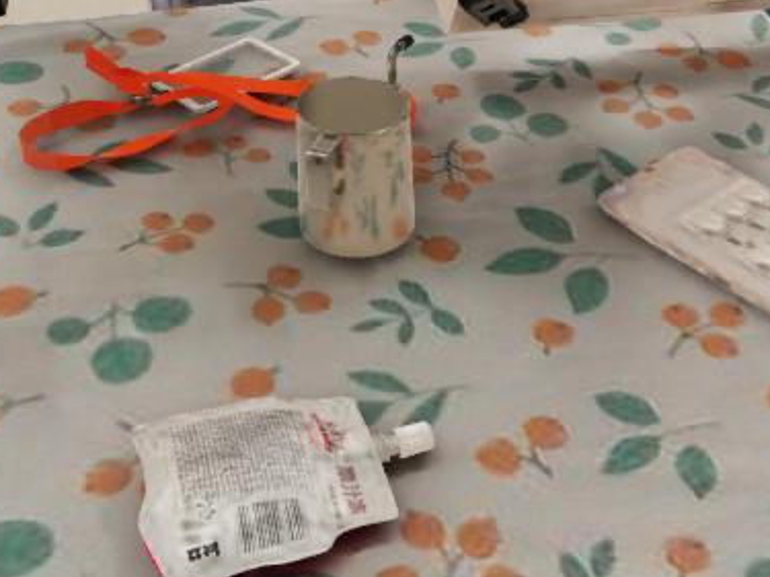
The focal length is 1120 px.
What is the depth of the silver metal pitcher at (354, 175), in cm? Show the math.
Physical span: about 10.6 cm
Endpoints: (354, 75), (354, 256)
Apparent span = 256 - 75 = 181 px
Distance from the camera = focal length * physical span / apparent span = 1120 * 10.6 / 181 = 65.6 cm
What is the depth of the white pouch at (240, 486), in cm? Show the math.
Physical span: about 12.3 cm
Endpoints: (139, 512), (400, 447)
Apparent span = sqrt((400 - 139)^2 + (512 - 447)^2) = 269 px
Distance from the camera = focal length * physical span / apparent span = 1120 * 12.3 / 269 = 51.2 cm
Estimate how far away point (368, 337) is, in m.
0.62
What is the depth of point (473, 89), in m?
0.83
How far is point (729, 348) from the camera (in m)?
0.64
